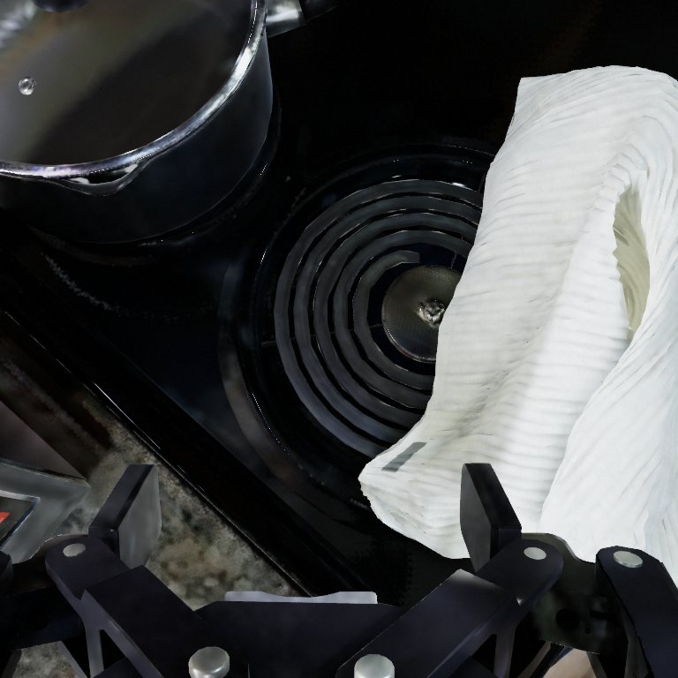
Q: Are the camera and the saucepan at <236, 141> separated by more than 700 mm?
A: No.
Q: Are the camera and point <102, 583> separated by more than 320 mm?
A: No.
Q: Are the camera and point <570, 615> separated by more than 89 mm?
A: Yes.
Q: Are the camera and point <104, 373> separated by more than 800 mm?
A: No.
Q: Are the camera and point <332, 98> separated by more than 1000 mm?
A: No.
